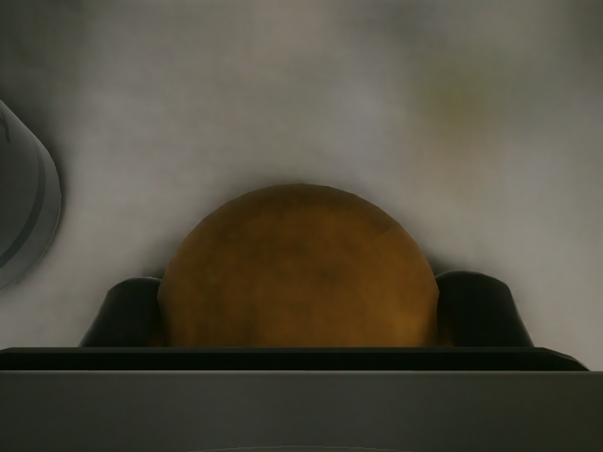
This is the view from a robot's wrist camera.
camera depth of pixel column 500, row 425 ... 0.7 inches.
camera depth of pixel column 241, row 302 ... 4.4 inches.
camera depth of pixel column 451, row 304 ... 4.7 inches.
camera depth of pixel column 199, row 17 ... 6.7 inches.
